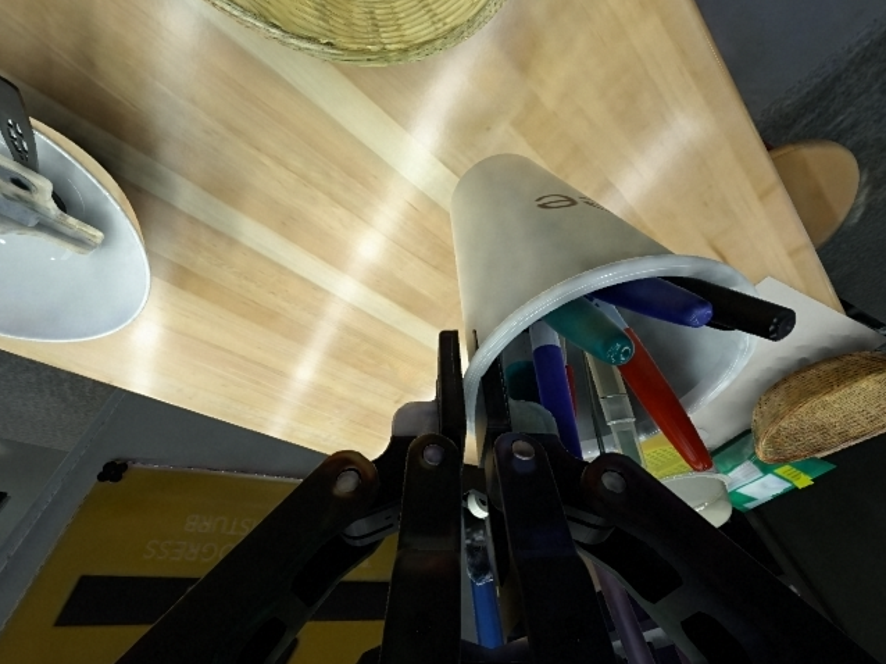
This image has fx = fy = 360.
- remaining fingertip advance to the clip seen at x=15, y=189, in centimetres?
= 13
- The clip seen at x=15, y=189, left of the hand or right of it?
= left
